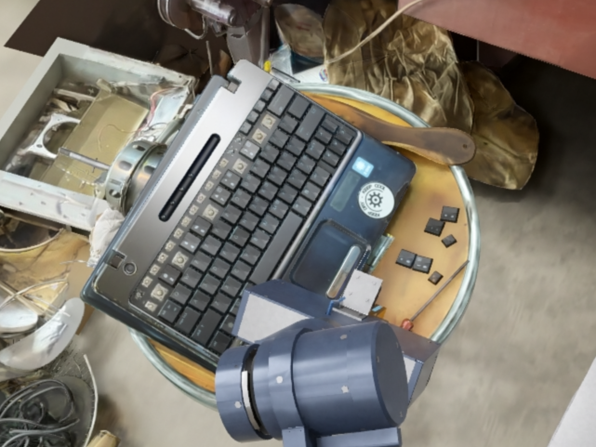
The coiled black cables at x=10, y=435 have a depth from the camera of fifty-three inches.
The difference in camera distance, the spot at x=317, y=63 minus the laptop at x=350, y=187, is twenty-nine inches.
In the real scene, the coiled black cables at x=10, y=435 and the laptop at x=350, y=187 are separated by thirty-one inches, point to point.
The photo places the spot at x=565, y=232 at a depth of fifty-eight inches.
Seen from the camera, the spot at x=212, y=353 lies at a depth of thirty-one inches.
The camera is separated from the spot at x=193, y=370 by thirty-three inches.
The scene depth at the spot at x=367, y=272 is thirty-four inches.
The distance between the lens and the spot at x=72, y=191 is fifty-seven inches.
